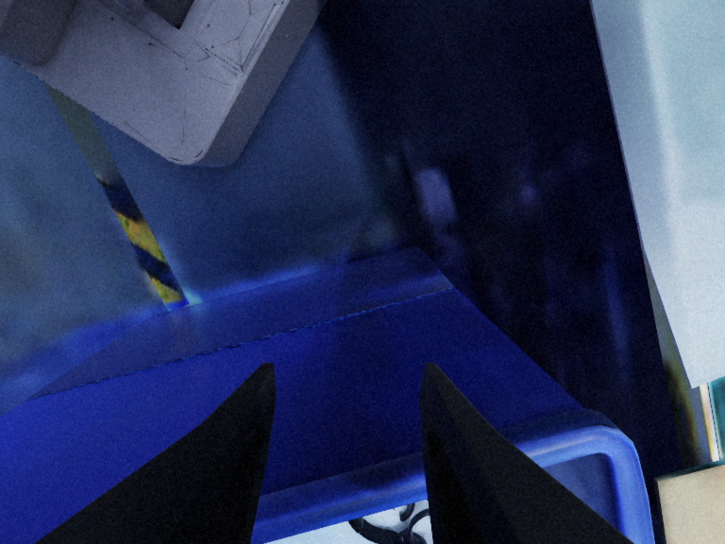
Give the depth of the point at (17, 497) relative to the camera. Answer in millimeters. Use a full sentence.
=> The point at (17, 497) sits 364 millimeters from the camera.
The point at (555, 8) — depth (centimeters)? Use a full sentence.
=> From where the picture was taken, the point at (555, 8) is about 86.2 centimeters away.
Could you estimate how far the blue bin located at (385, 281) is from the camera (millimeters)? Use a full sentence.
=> The blue bin located at (385, 281) has a depth from the camera of 727 millimeters.
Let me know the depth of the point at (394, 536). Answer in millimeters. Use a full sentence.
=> The z-distance from the camera to the point at (394, 536) is 663 millimeters.
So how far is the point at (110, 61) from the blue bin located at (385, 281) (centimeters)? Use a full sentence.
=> The direct distance between the point at (110, 61) and the blue bin located at (385, 281) works out to 57.6 centimeters.
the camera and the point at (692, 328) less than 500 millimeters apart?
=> Yes.
